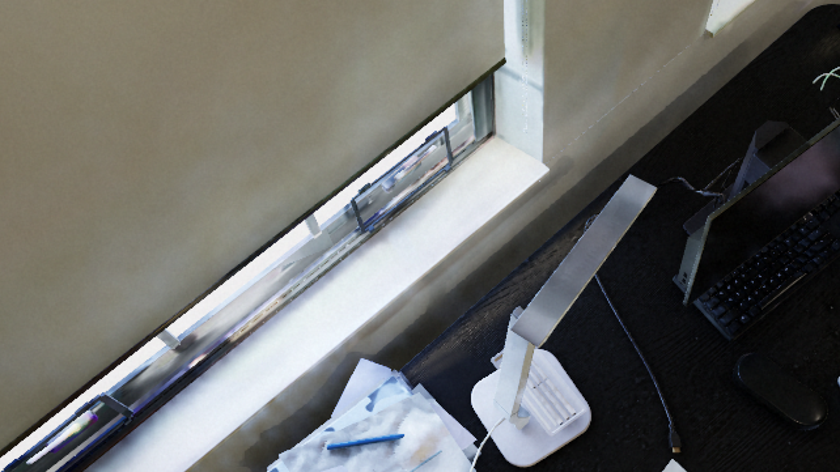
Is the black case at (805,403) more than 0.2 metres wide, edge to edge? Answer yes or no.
No
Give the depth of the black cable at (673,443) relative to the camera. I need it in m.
1.55
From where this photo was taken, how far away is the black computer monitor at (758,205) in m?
1.41
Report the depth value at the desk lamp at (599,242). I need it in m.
1.37
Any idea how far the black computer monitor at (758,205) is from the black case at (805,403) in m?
0.39
